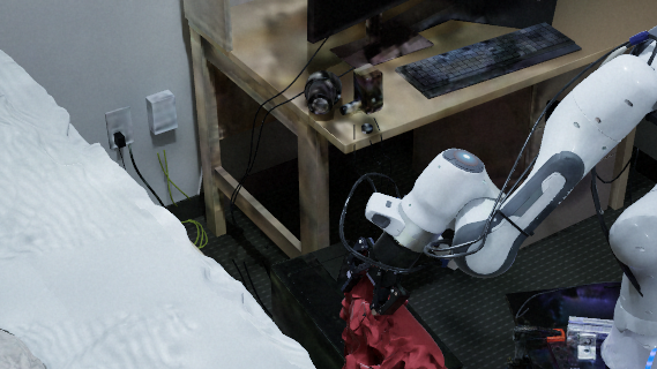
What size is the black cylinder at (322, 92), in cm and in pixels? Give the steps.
Real span ≈ 9.5 cm
Opposite edges: (303, 92), (341, 92)
Apparent span = 341 − 303 = 38 px
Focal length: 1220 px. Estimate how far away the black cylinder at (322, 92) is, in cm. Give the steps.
Depth = focal length × real span ÷ apparent span = 1220 × 9.5 ÷ 38 = 305.0 cm
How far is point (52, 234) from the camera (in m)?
2.021
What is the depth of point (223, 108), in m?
3.722
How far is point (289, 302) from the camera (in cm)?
305.0
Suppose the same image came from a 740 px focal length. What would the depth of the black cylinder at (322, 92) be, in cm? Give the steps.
Depth = focal length × real span ÷ apparent span = 740 × 9.5 ÷ 38 = 185.0 cm
